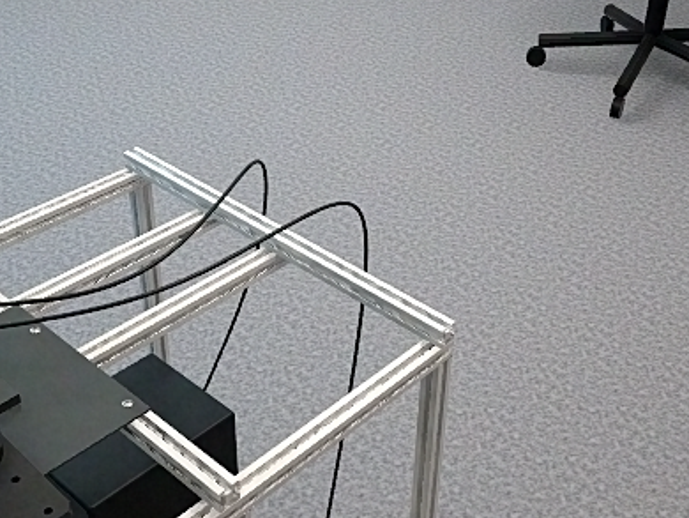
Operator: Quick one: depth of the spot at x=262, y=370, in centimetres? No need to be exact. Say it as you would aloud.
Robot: one hundred seventy-five centimetres
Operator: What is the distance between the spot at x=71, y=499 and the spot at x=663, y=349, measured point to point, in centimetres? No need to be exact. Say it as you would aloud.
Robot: one hundred sixteen centimetres
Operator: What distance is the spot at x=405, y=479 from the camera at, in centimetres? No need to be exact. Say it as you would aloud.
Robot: one hundred fifty-five centimetres
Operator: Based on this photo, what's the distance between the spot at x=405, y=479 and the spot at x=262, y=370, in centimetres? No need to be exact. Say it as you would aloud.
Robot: thirty-five centimetres
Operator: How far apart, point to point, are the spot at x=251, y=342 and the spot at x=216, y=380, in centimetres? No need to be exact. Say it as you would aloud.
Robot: twelve centimetres
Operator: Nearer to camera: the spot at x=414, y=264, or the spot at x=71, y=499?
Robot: the spot at x=71, y=499
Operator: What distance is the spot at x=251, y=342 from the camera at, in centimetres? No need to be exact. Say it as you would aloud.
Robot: one hundred eighty-two centimetres
